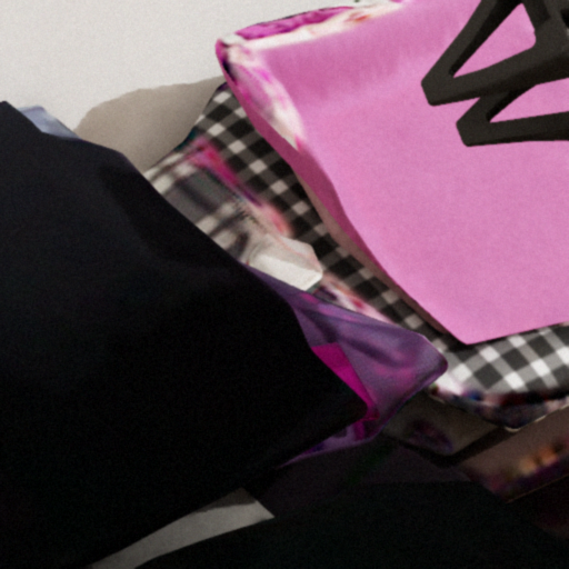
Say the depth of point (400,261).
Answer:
About 39.2 inches
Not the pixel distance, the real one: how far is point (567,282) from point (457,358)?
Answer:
About 3.2 inches
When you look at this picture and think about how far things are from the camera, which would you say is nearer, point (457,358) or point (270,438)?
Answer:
Point (270,438)
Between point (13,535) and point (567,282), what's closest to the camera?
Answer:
Point (13,535)
